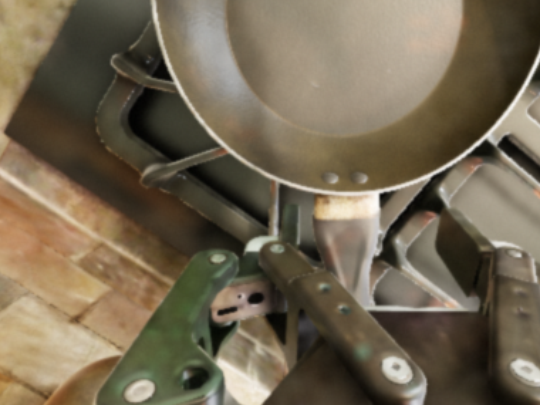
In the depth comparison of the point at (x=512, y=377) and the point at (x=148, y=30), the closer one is the point at (x=512, y=377).
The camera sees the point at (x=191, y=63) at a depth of 208 mm.
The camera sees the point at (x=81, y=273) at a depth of 288 mm.
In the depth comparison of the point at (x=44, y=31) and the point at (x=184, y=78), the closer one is the point at (x=184, y=78).
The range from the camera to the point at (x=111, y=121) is 276 mm.
